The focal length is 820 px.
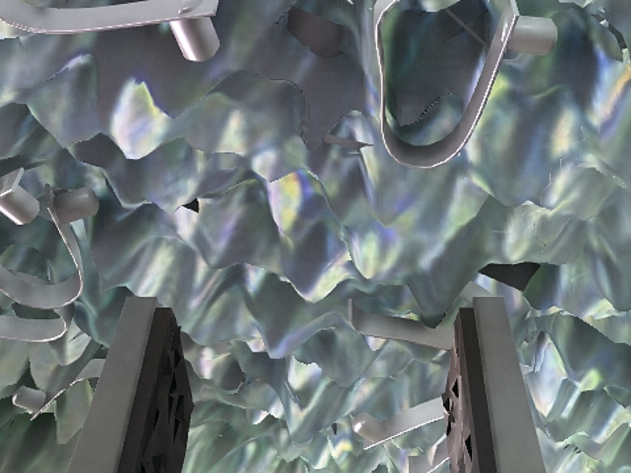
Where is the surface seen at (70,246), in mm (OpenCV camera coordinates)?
(-51, 2, 174)

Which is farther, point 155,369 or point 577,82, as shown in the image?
point 577,82

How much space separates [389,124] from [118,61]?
4.9 cm

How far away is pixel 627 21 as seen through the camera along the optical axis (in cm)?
13.0

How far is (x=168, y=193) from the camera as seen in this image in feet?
0.557

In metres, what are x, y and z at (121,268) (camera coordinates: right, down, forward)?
(-0.042, 0.007, 0.181)

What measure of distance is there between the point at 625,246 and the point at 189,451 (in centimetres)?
16.1

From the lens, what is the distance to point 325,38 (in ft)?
0.494

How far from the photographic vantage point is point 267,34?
145 millimetres

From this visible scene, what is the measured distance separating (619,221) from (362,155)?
0.051 m

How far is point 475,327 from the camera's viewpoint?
0.346 ft

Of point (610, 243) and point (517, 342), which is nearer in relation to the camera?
point (610, 243)

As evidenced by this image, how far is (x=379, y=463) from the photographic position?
26.6 centimetres

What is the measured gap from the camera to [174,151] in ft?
0.551

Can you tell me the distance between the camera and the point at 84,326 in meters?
0.201

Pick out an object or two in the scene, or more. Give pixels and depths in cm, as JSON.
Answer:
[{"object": "curved metal clip", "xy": [544, 36], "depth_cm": 13.0}]

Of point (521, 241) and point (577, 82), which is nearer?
point (577, 82)
